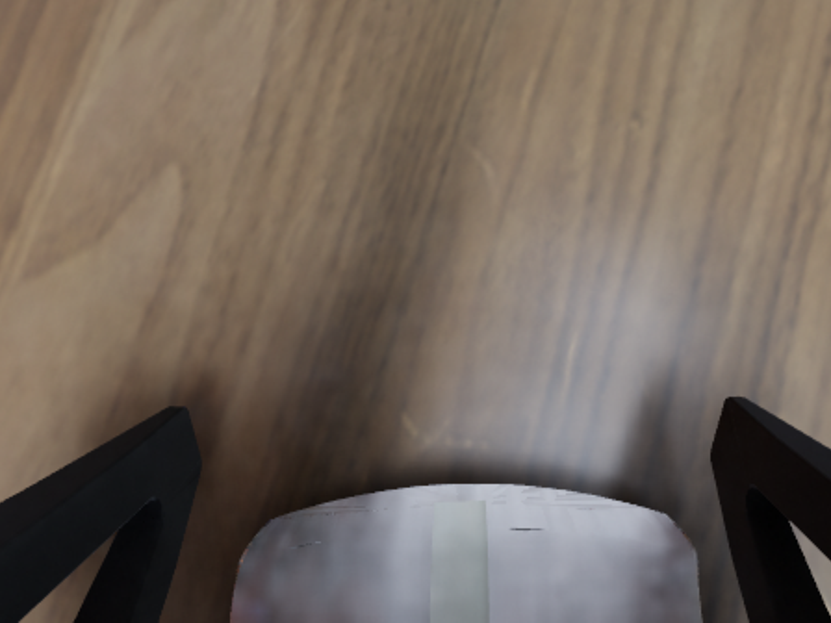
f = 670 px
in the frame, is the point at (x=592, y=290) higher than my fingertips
yes
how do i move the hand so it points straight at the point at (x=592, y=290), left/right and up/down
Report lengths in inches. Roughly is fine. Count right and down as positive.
(1, 0)
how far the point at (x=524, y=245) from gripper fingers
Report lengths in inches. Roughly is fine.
2
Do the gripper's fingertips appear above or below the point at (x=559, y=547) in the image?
above
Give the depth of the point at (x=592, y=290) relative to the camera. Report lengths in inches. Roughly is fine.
6
